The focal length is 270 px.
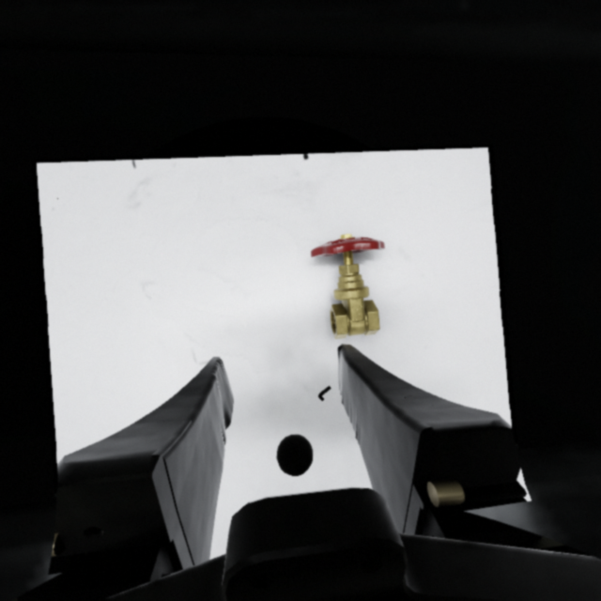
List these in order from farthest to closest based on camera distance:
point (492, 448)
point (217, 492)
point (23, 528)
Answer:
1. point (217, 492)
2. point (492, 448)
3. point (23, 528)

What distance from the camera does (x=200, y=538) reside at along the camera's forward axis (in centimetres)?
7.2

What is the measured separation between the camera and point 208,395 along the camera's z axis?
0.296ft

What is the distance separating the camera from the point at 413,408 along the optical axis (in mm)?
73

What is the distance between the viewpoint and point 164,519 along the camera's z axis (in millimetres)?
54

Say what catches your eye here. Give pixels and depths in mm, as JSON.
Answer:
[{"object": "brass gate valve", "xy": [350, 294], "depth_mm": 188}]

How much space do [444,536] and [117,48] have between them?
85 mm

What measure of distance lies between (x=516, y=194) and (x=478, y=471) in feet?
0.231

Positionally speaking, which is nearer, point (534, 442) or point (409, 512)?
point (534, 442)

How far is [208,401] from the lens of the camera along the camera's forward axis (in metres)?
0.090

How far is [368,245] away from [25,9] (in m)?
0.171

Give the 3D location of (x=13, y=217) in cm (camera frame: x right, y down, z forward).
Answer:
(-1.4, -0.4, 1.4)

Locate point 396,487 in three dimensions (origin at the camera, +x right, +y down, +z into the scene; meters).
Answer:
(0.026, 0.050, 0.073)

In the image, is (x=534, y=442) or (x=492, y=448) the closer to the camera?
(x=534, y=442)

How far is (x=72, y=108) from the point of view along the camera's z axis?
1.4 centimetres

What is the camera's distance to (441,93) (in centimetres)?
1.6

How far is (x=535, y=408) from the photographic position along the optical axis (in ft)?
0.052
